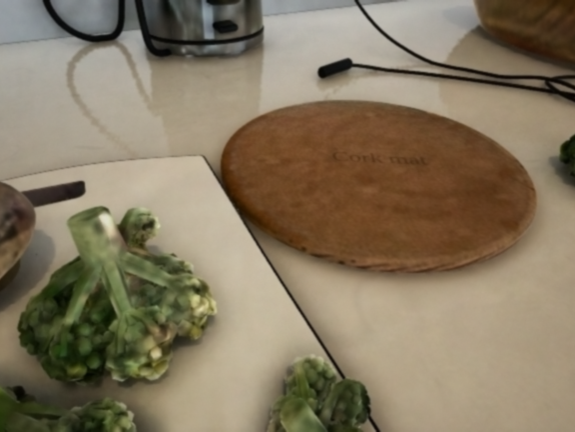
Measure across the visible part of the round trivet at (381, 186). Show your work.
Actual size ≈ 17.3 cm
Edges: (220, 160), (535, 212)
Size in pixels = √((535 - 220)² + (212 - 160)²) = 319 px
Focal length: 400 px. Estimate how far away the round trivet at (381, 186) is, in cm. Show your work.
Depth = focal length × actual size / size in pixels = 400 × 17.3 / 319 = 21.7 cm
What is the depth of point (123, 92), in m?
0.346
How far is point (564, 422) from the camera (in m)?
0.129
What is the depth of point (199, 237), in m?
0.183
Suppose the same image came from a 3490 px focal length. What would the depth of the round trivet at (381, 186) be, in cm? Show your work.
Depth = focal length × actual size / size in pixels = 3490 × 17.3 / 319 = 189.3 cm
